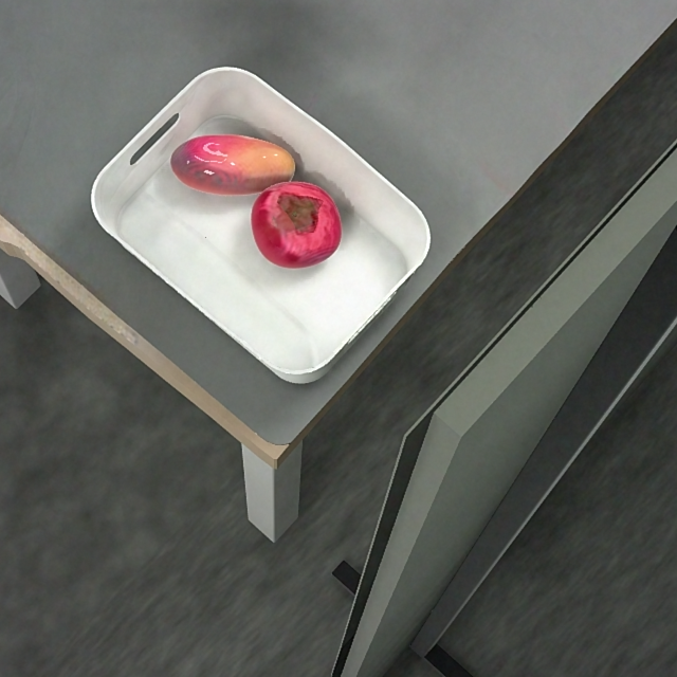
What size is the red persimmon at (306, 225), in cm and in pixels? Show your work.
Actual size ≈ 8.8 cm
Opposite edges: (250, 225), (341, 225)
Size in pixels = 341 - 250 = 91 px
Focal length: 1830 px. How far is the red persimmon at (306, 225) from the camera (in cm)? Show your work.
Distance from the camera = focal length · actual size / size in pixels = 1830 · 8.8 / 91 = 177.0 cm
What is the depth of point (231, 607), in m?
2.481
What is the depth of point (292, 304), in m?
1.785
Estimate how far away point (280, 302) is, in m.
1.784
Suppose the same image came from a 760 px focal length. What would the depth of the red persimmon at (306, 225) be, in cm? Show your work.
Distance from the camera = focal length · actual size / size in pixels = 760 · 8.8 / 91 = 73.5 cm
